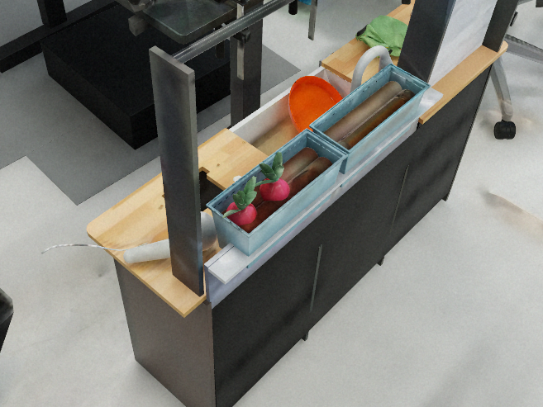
Q1. Relative to the camera, is the white vr controller at x=151, y=252 nearer than the surface at x=330, y=268? True or false?
A1. true

Q2. The surface at x=394, y=7 and the white vr controller at x=151, y=252: distance? [metres] Number only.
A2. 1.96

Q3. closest to cam between the toy radish at x=269, y=191 and the faucet at x=380, y=49?
A3. toy radish

